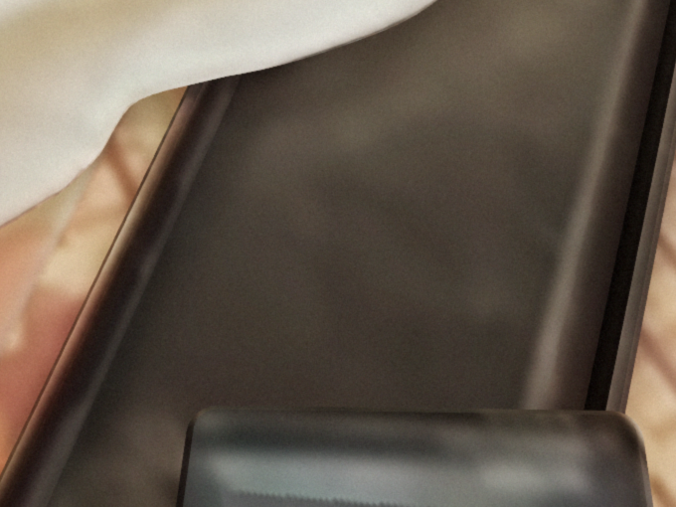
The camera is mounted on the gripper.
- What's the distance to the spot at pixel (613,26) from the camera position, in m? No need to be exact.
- 0.22 m.
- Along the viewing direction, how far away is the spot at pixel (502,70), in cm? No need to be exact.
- 21 cm.
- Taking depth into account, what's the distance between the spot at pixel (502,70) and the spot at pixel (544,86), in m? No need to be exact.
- 0.01 m.
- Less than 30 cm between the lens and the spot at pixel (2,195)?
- Yes.
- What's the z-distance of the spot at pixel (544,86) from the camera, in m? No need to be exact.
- 0.21 m.
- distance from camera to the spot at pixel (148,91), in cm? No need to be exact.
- 20 cm.
